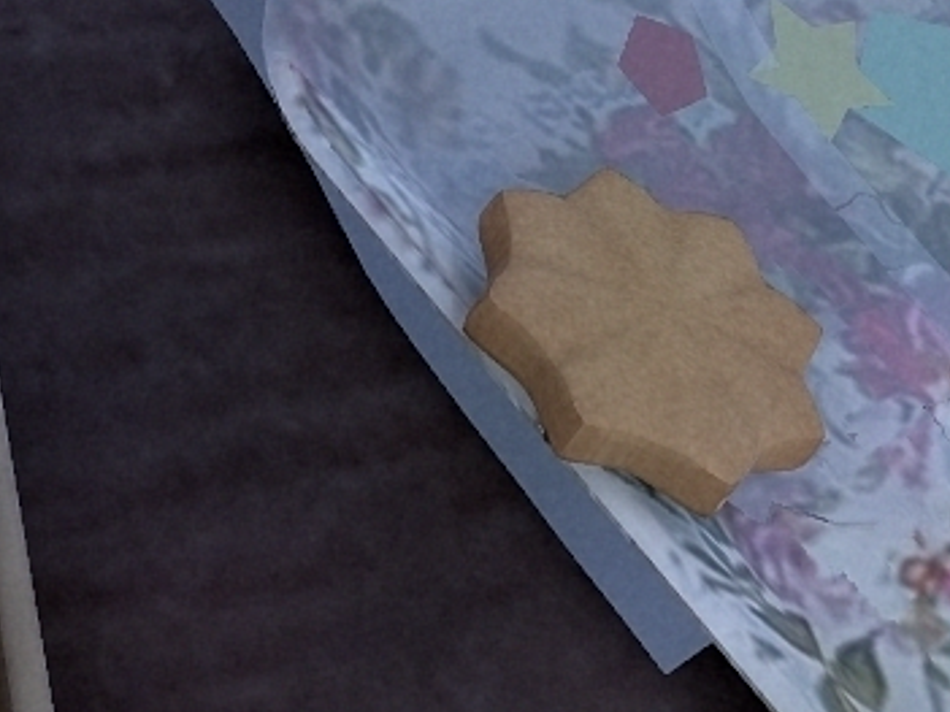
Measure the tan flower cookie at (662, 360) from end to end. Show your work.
Real span ≈ 4.0 cm
Edges: (523, 189), (754, 473)
Span in the image = √((754 − 523)² + (473 − 189)²) = 366 px
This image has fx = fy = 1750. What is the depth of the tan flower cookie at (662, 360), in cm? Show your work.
Depth = focal length × real span / span in the image = 1750 × 4.0 / 366 = 19.1 cm
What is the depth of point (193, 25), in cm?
21.8
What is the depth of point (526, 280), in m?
0.18
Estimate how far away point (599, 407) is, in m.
0.18
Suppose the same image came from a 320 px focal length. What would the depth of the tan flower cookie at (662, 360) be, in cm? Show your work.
Depth = focal length × real span / span in the image = 320 × 4.0 / 366 = 3.5 cm
